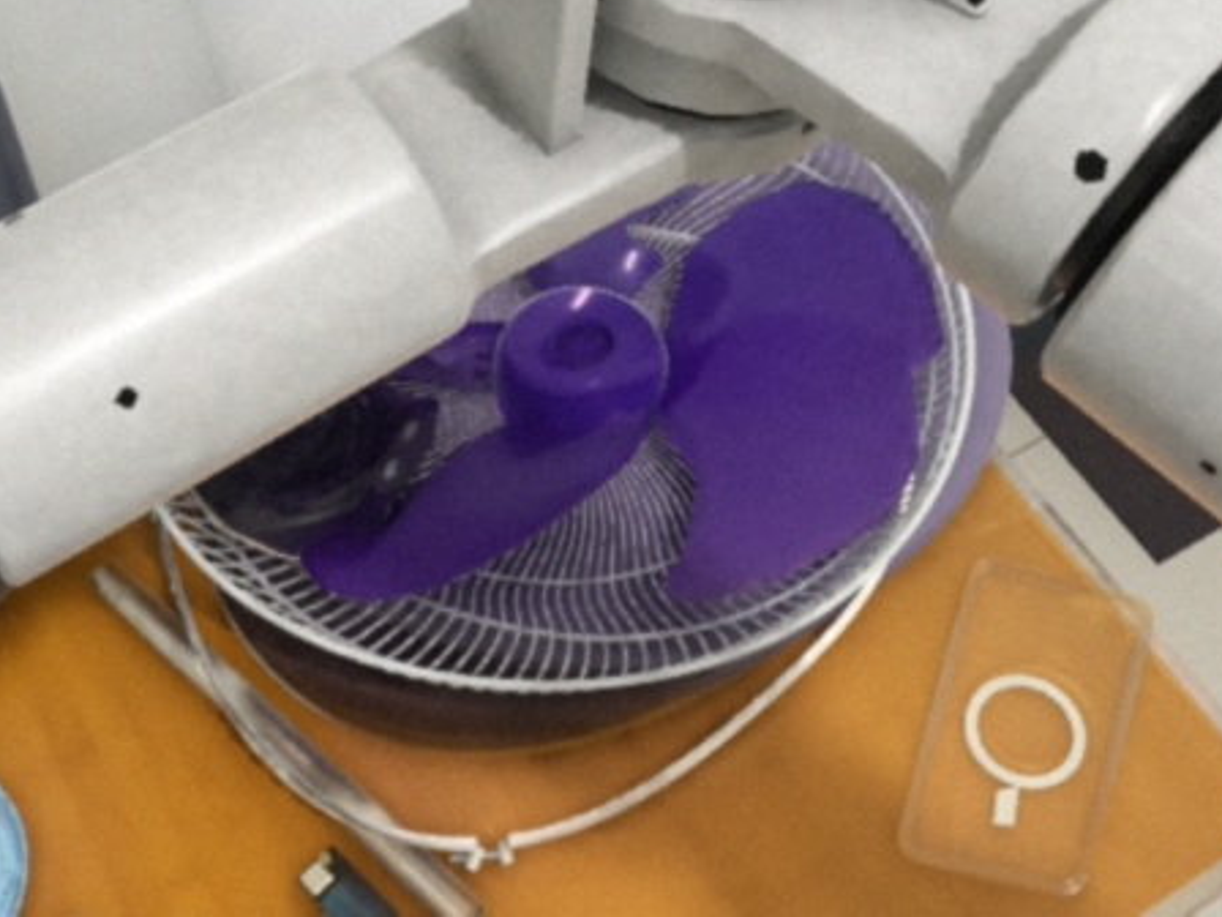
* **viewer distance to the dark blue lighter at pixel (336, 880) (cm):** 88
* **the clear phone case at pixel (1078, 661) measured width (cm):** 9
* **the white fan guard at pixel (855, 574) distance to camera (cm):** 88
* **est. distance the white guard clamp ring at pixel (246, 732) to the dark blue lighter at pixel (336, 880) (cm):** 8
